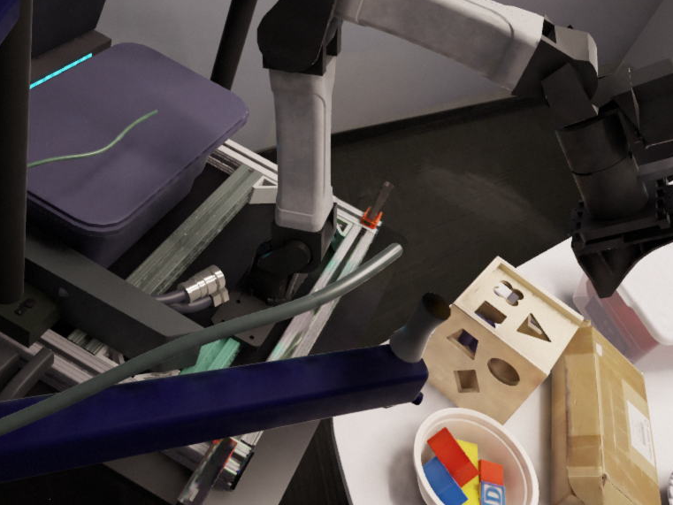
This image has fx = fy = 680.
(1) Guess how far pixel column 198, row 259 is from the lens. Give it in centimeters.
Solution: 95.6cm.
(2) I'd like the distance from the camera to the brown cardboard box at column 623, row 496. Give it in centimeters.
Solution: 81.5cm.
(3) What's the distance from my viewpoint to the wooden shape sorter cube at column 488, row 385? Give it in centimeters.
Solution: 88.1cm.
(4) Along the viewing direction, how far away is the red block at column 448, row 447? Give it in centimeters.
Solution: 81.1cm.
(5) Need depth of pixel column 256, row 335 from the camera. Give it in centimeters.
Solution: 84.0cm.
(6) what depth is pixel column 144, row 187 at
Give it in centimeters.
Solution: 77.2cm.
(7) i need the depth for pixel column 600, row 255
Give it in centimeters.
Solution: 69.5cm.
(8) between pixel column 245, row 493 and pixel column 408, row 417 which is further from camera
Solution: Pixel column 408, row 417.
